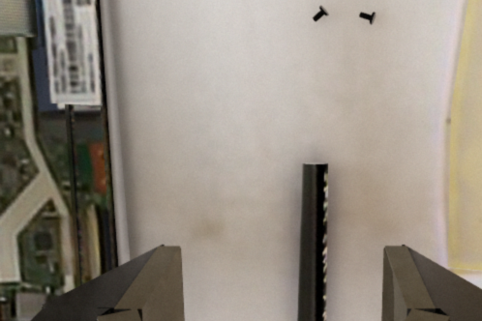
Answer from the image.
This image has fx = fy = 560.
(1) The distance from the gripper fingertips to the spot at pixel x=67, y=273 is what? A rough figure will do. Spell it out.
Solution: Three inches
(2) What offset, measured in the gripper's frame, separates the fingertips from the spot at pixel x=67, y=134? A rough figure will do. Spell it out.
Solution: Left: three inches, up: two inches, forward: one inch
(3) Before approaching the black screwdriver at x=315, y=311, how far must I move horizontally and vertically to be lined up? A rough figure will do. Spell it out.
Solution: Right: zero inches, down: one inch
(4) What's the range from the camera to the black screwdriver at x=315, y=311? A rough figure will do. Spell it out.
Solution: Eight inches
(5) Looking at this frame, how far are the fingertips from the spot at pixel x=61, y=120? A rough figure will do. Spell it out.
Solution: Four inches
